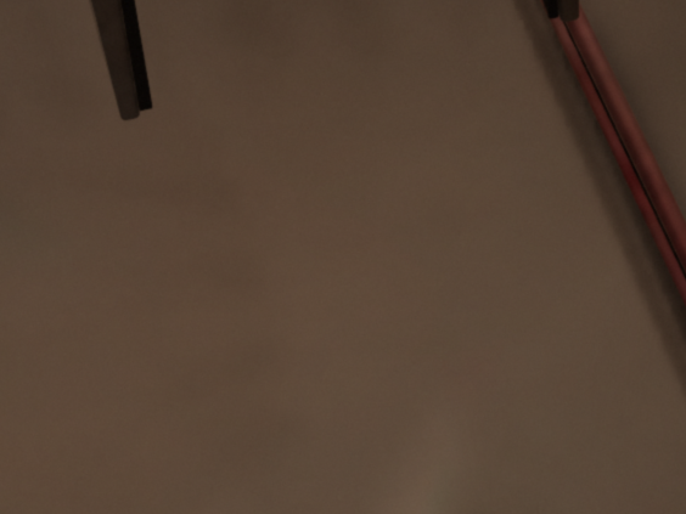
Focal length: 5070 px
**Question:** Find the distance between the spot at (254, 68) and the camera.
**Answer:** About 1.23 metres

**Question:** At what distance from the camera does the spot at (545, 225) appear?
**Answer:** About 1.20 metres

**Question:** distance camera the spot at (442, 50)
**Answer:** About 1.23 metres

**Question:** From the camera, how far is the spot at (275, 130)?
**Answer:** About 1.21 metres

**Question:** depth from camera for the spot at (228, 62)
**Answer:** About 1.23 metres

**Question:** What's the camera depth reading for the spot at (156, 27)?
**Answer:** About 1.24 metres

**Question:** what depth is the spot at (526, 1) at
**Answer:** About 1.24 metres

